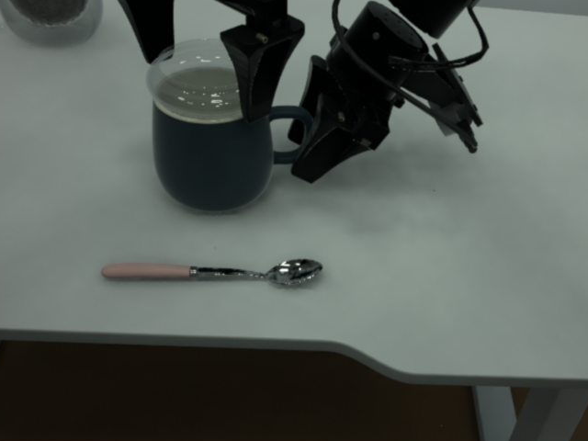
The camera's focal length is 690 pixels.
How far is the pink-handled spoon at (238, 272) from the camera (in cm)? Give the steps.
Real span ≈ 15.1 cm
Edges: (101, 275), (320, 271)
Span in the image = √((320 - 101)² + (275 - 271)²) = 219 px
Distance = focal length · real span / span in the image = 690 · 15.1 / 219 = 47.6 cm
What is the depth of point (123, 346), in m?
1.36
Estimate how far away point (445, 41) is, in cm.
81.0
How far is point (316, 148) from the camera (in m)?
0.53
